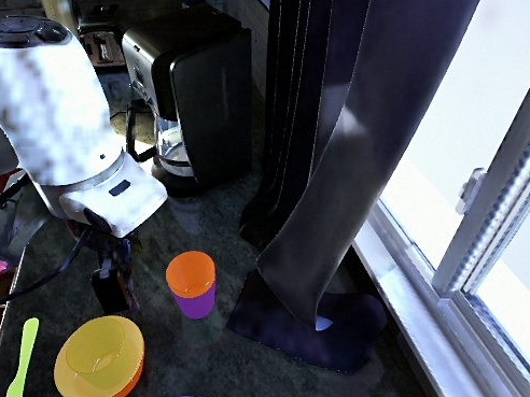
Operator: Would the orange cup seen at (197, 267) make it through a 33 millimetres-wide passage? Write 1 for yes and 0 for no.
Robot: 0
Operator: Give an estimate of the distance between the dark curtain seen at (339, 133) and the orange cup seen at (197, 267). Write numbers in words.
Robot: Three hundred fifty-eight millimetres.
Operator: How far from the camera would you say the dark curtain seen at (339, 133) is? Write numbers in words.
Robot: Four hundred twenty-seven millimetres.
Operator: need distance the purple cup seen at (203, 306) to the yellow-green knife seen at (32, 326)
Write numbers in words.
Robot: Two hundred eighty-nine millimetres.
